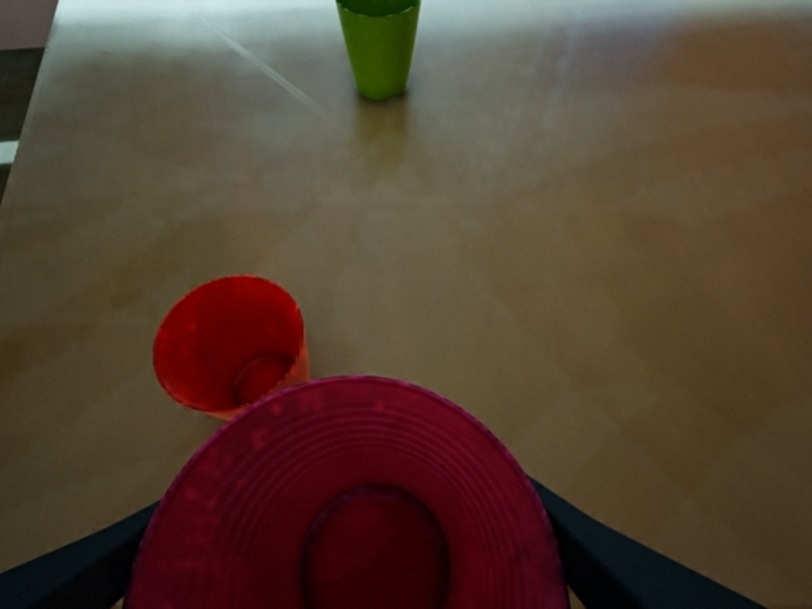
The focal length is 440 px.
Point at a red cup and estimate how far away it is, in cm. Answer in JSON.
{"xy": [204, 368], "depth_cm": 26.6}
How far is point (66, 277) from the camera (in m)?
0.346
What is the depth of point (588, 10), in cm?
51.9
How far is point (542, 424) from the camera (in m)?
0.289
